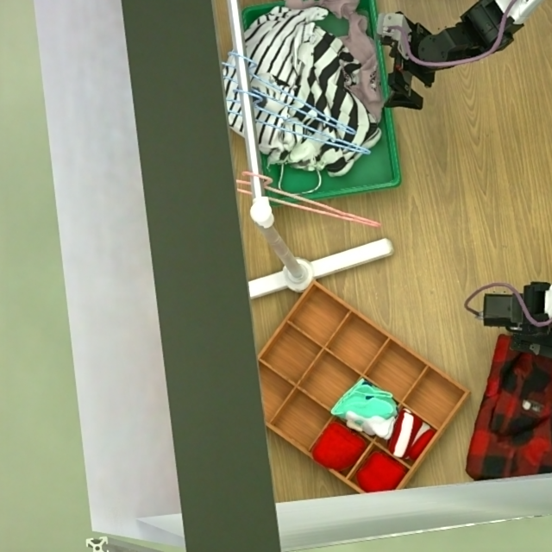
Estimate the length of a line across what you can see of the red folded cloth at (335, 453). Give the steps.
Physical size ≈ 8.3 cm
Endpoints: (326, 467), (351, 430)
Size in pixels = sqrt((351 - 326)^2 + (467 - 430)^2) = 45 px
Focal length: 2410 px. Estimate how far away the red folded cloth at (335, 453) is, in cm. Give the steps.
Distance = focal length * physical size / size in pixels = 2410 * 8.3 / 45 = 444.5 cm
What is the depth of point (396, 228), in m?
4.358
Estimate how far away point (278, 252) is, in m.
4.065
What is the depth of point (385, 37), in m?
4.057
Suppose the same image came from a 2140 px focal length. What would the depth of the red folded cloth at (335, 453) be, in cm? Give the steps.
Distance = focal length * physical size / size in pixels = 2140 * 8.3 / 45 = 394.7 cm
